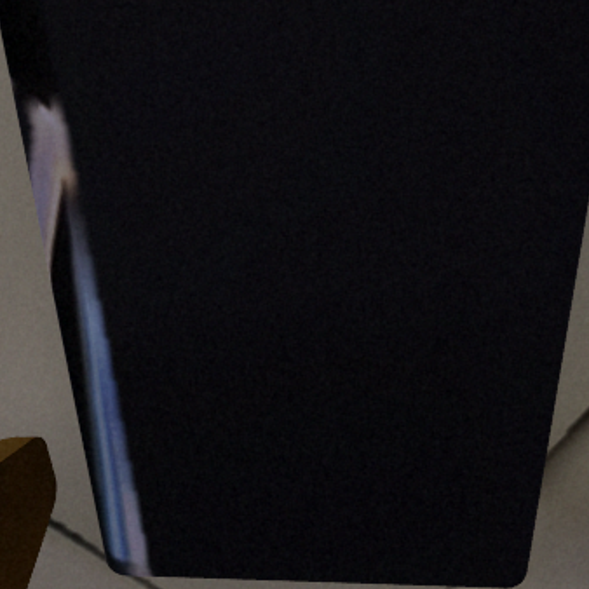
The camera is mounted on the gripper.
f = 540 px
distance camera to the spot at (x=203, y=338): 9 cm
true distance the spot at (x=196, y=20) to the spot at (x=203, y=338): 5 cm
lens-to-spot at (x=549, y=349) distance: 9 cm
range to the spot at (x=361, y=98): 8 cm
